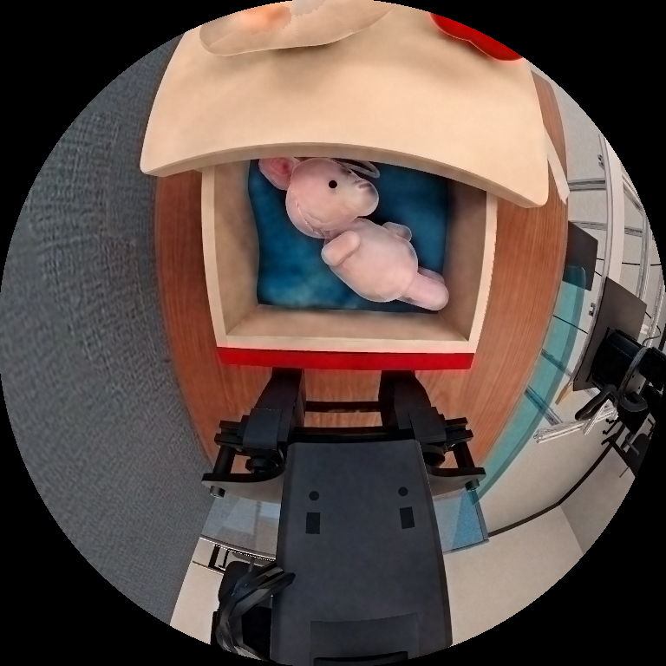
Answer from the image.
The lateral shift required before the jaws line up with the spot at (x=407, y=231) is 27 millimetres right.
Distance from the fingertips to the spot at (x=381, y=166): 107 millimetres.
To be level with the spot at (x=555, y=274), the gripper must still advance 69 millimetres.
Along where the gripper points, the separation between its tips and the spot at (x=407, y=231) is 14 millimetres.
